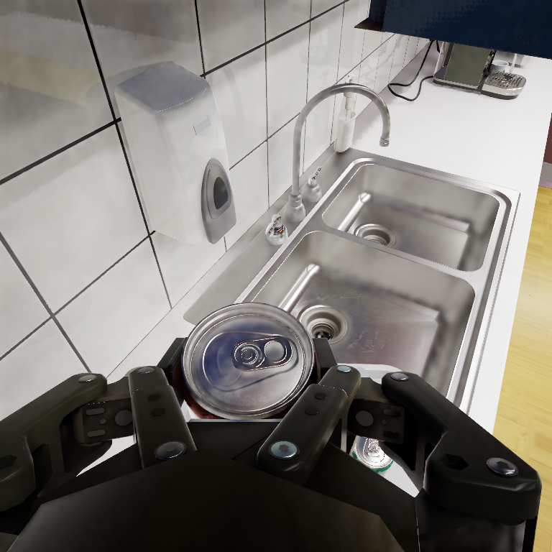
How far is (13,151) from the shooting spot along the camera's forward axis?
43.2 cm

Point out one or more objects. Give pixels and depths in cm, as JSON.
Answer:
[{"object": "dispenser lever", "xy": [215, 222], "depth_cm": 64.7}, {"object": "white soap bottle", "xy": [345, 137], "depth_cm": 124.0}, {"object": "faucet spout", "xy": [320, 97], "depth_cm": 82.0}, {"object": "drip tray", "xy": [497, 90], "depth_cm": 155.7}]

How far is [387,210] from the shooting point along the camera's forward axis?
127.3cm

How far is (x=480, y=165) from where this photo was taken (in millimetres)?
1226

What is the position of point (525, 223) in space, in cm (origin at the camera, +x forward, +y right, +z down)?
(102.7, 65.0, -13.8)

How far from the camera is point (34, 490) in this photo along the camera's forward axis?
0.093 m

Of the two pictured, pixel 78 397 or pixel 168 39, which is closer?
pixel 78 397

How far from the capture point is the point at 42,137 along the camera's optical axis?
0.455m

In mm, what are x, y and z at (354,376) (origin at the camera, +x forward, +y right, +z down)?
(136, 27, 35)

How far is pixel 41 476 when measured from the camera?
11.4 cm

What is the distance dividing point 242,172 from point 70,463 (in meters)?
0.812

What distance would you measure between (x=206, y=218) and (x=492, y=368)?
585 mm

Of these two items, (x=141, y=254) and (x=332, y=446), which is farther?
(x=141, y=254)

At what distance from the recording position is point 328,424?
10.1 centimetres

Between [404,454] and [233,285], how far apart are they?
2.472 ft

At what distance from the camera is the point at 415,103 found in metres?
1.555

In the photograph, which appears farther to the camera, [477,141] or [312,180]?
[477,141]

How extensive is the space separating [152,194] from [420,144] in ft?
3.371
